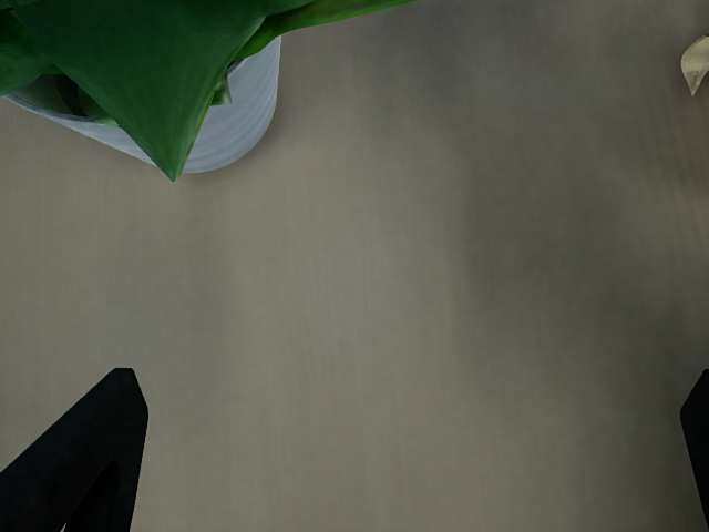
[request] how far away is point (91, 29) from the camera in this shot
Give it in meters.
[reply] around 0.140m
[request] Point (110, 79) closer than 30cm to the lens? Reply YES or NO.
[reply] YES
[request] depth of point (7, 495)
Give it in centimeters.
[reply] around 7.3cm
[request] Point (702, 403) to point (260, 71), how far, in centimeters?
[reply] around 16.7cm
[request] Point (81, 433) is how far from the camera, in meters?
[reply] around 0.085m
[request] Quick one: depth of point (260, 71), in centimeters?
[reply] around 20.8cm
